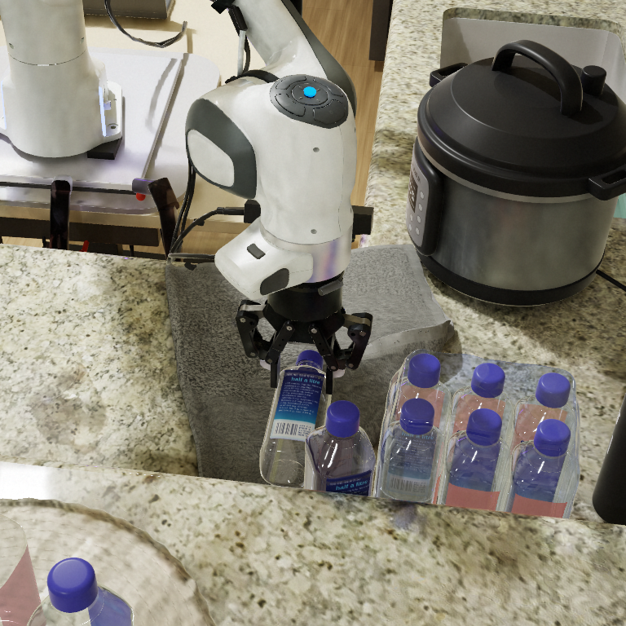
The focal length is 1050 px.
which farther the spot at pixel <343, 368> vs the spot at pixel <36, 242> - the spot at pixel <36, 242>
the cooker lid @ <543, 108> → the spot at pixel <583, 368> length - 0.3 m
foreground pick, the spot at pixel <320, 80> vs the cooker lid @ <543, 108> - the spot at pixel <320, 80>
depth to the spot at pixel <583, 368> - 1.3 m
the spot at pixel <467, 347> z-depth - 1.3 m
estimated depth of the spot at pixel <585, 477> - 1.1 m
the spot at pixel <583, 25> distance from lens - 2.0 m
